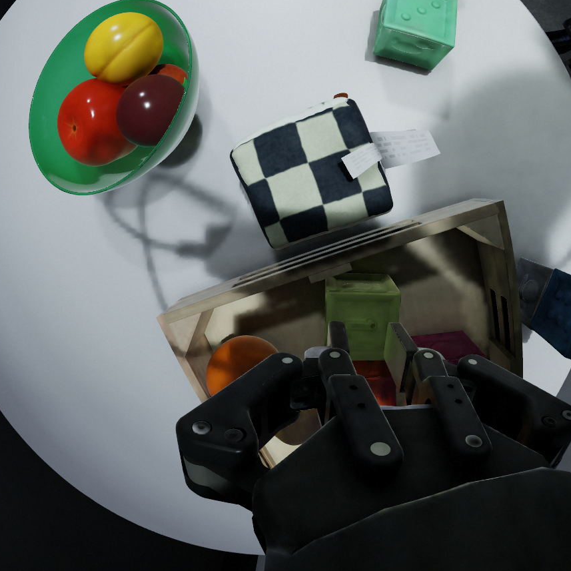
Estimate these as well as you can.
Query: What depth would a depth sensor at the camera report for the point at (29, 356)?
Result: 35.2 cm
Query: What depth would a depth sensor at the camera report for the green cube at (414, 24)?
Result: 15.9 cm
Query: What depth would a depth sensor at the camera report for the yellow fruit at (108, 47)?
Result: 15.0 cm
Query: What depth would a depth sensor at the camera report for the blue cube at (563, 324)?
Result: 17.0 cm
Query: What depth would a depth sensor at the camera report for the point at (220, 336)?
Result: 29.4 cm
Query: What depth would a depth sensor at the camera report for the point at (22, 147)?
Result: 26.7 cm
